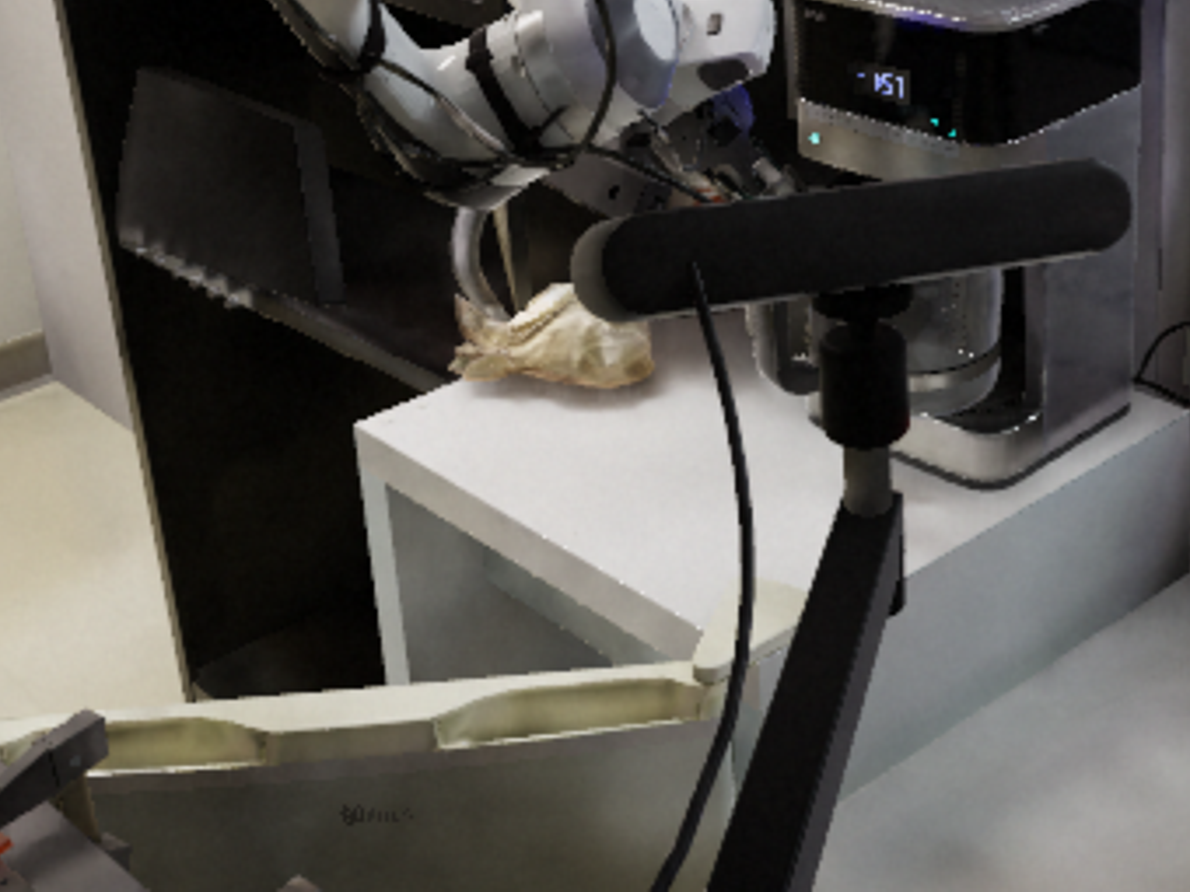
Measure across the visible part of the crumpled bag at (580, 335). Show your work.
Actual span ≈ 15.7 cm
Opposite edges: (462, 329), (650, 339)
Apparent span = √((650 − 462)² + (339 − 329)²) = 188 px
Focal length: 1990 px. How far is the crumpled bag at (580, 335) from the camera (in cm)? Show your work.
Depth = focal length × actual span / apparent span = 1990 × 15.7 / 188 = 166.2 cm
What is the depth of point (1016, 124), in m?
1.367
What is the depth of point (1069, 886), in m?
1.263
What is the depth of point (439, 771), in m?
1.262
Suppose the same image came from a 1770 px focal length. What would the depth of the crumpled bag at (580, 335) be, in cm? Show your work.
Depth = focal length × actual span / apparent span = 1770 × 15.7 / 188 = 147.8 cm
